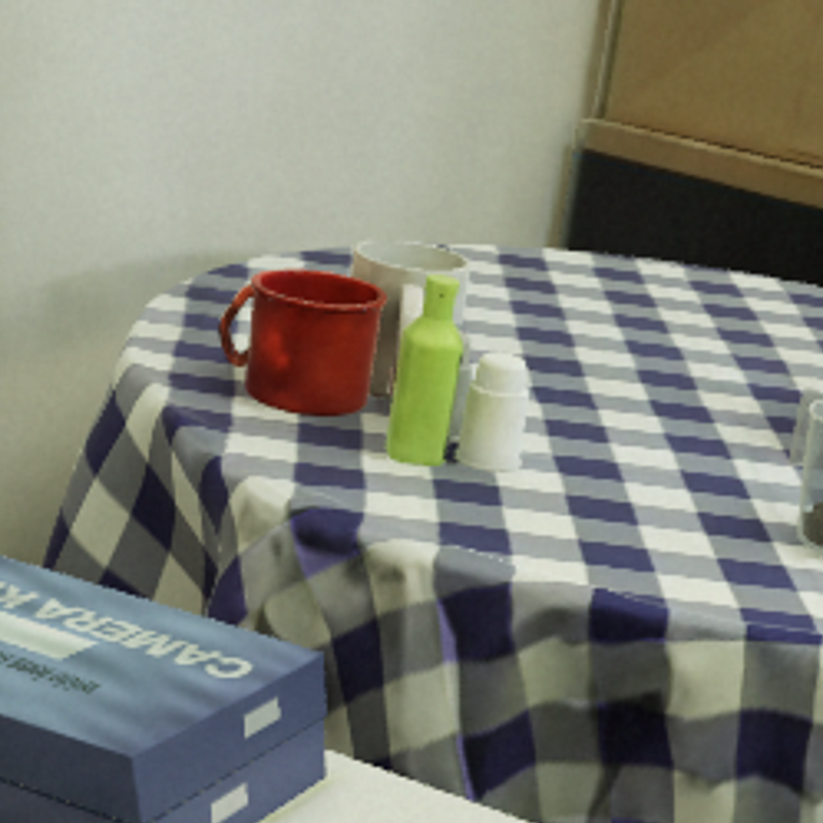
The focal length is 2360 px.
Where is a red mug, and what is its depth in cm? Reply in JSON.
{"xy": [299, 352], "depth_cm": 157.3}
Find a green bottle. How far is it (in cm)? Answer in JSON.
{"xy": [428, 441], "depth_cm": 152.4}
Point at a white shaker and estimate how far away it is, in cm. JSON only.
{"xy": [504, 404], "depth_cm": 152.5}
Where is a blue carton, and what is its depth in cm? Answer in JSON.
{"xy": [14, 708], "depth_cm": 96.5}
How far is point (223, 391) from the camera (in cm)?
161.7
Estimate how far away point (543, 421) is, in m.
1.662
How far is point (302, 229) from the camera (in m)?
2.302
